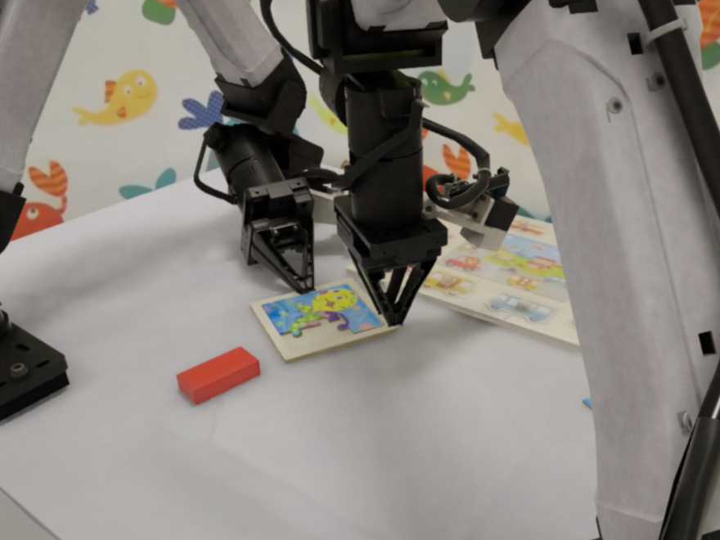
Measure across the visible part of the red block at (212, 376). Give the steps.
Actual size ≈ 6.4 cm
Opposite edges: (181, 391), (256, 358)
Apparent size = √((256 - 181)² + (391 - 358)²) = 82 px
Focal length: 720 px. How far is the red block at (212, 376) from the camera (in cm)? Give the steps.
Depth = focal length · actual size / apparent size = 720 · 6.4 / 82 = 56.2 cm
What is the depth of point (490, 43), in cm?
28.1
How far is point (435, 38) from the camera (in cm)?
49.6
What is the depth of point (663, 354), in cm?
23.1
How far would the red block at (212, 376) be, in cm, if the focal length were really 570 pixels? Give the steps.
Depth = focal length · actual size / apparent size = 570 · 6.4 / 82 = 44.5 cm
